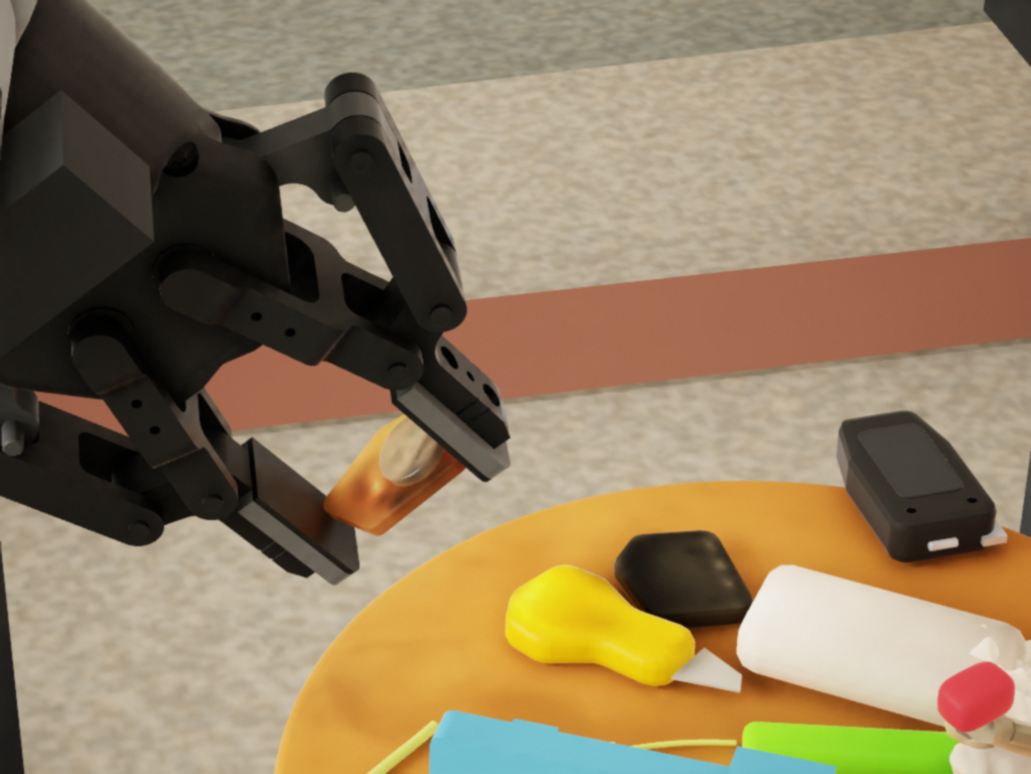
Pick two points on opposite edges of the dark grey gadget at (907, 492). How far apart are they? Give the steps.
True size ≈ 4.0 cm
Edge pixels: (866, 521), (960, 457)
Size in the image = sqrt((960 - 866)^2 + (521 - 457)^2) = 114 px
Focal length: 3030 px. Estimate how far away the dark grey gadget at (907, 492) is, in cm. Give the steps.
Depth = focal length * true size / size in the image = 3030 * 4.0 / 114 = 106.3 cm
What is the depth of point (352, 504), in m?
0.735
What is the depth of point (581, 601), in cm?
97.2
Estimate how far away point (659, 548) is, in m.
1.002
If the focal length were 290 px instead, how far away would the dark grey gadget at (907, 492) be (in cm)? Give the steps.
Depth = focal length * true size / size in the image = 290 * 4.0 / 114 = 10.2 cm
